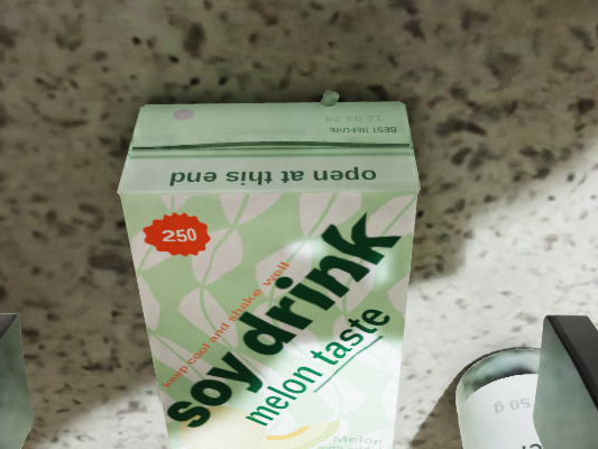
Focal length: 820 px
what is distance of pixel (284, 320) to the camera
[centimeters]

~20.5cm

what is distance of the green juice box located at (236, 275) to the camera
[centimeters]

~19.5cm

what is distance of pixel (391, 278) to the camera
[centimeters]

~19.6cm

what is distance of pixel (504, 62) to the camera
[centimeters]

~20.0cm

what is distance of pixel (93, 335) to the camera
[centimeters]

~26.4cm

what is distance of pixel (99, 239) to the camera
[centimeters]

~23.8cm

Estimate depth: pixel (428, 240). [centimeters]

~23.8cm

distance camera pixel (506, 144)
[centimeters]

~21.6cm

